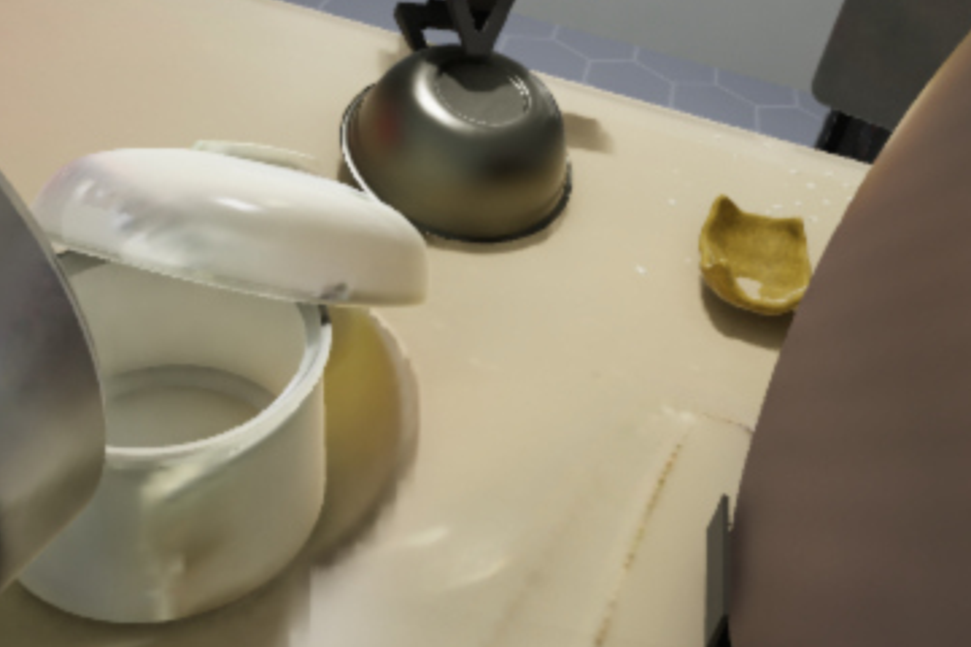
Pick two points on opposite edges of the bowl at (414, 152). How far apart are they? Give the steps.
True span ≈ 14.0 cm
Opposite edges: (340, 142), (566, 142)
Span in the image = 566 - 340 = 226 px
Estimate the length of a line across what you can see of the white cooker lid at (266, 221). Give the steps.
True span ≈ 15.4 cm
Opposite edges: (49, 178), (428, 253)
Span in the image = sqrt((428 - 49)^2 + (253 - 178)^2) = 386 px
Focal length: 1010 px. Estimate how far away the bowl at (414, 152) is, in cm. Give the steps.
Distance from the camera = focal length * true span / span in the image = 1010 * 14.0 / 226 = 62.6 cm
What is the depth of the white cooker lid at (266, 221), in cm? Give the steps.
Distance from the camera = focal length * true span / span in the image = 1010 * 15.4 / 386 = 40.3 cm
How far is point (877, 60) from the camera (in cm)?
103.7
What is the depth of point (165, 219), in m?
0.381
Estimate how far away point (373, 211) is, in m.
0.436
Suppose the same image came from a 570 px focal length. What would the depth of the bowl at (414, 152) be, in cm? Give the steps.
Distance from the camera = focal length * true span / span in the image = 570 * 14.0 / 226 = 35.3 cm
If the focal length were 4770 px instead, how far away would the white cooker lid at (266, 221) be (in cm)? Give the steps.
Distance from the camera = focal length * true span / span in the image = 4770 * 15.4 / 386 = 190.3 cm
